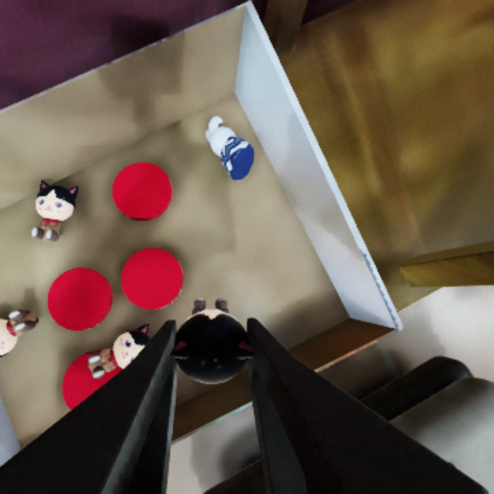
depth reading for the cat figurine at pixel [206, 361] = 10 cm
